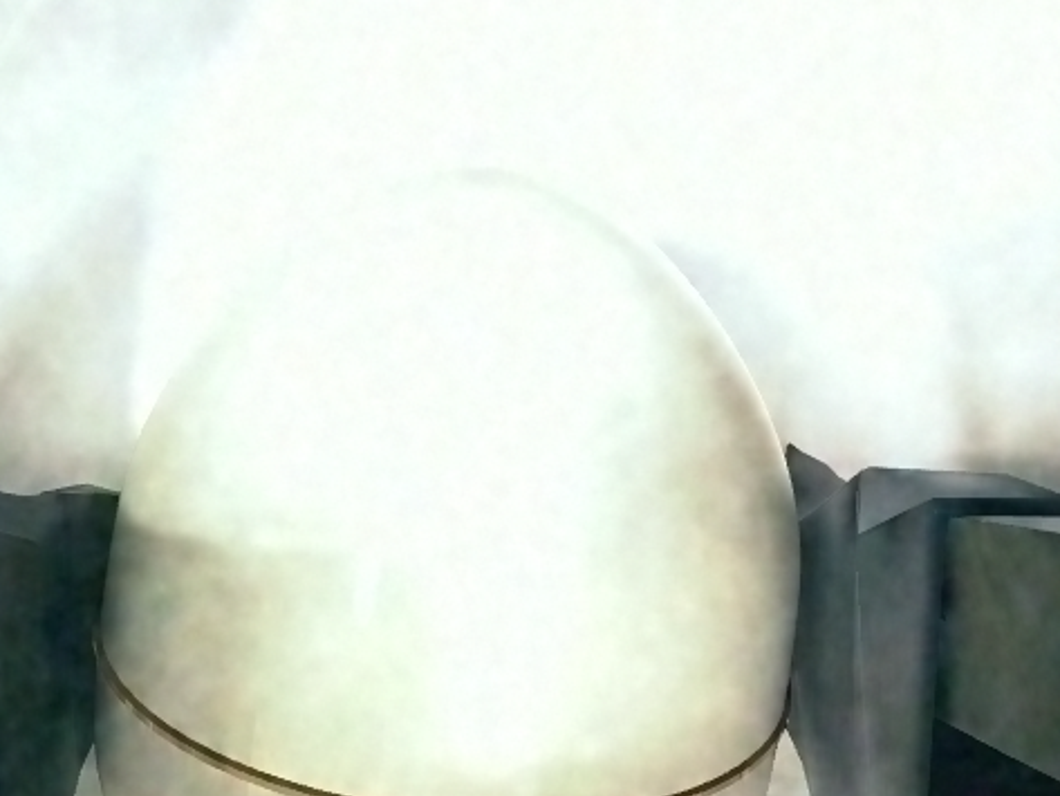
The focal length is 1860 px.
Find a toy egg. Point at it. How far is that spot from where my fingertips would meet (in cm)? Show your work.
Where the fingertips would meet: at (446, 531), depth: about 11.6 cm
Toy egg: at (579, 595), depth: about 8.7 cm
Ahead = object depth - fingertip depth = 8.7 - 11.6 = -2.9 cm
Right of the fingertips: about 0.6 cm
Down from the fingertips: about 0.0 cm
Distance = sqrt(ahead^2 + right^2 + down^2) = sqrt((-2.9)^2 + 0.6^2 + 0.0^2) = 3.0 cm
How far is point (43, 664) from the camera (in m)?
0.093
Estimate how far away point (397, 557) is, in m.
0.087
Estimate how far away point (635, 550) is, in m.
0.088
